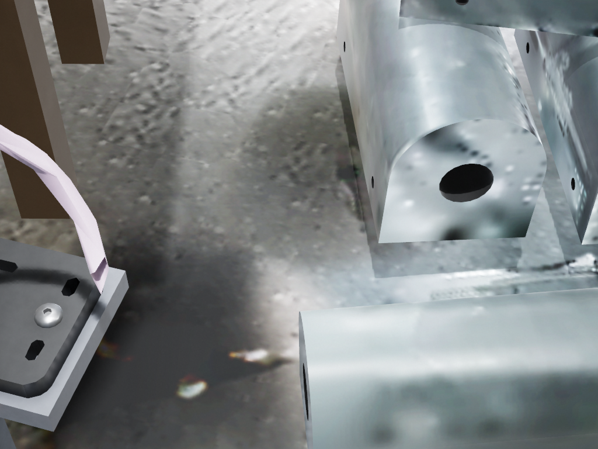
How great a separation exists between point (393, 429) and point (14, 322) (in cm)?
42.1

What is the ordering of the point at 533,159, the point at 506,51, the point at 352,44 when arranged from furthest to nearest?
the point at 352,44, the point at 506,51, the point at 533,159

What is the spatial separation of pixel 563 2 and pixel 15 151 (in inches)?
25.37

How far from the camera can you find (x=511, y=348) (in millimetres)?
812

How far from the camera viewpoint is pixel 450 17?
94.2 centimetres

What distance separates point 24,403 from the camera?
437 mm

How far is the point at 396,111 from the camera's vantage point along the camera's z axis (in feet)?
3.01

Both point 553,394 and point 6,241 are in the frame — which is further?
point 553,394

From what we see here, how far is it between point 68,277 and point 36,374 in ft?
0.17

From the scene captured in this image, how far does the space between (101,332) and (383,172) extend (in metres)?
0.49

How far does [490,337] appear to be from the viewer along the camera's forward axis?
81.6 centimetres

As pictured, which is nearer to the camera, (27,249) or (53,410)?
(53,410)

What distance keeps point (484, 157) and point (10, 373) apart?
21.75 inches

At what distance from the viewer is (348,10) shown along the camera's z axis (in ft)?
3.56

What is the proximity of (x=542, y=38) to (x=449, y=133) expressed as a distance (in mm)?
253

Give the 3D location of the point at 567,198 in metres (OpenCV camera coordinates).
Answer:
(0.255, -0.025, 1.007)

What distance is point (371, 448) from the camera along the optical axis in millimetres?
817

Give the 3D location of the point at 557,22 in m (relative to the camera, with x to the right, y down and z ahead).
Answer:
(0.226, -0.176, 0.928)

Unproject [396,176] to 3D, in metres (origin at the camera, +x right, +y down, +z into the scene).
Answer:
(0.083, -0.041, 0.905)

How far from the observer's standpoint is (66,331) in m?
0.45

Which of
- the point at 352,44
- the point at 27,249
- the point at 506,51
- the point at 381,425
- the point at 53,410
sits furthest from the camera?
the point at 352,44

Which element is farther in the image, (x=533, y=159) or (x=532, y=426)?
(x=533, y=159)

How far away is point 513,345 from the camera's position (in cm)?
81.3
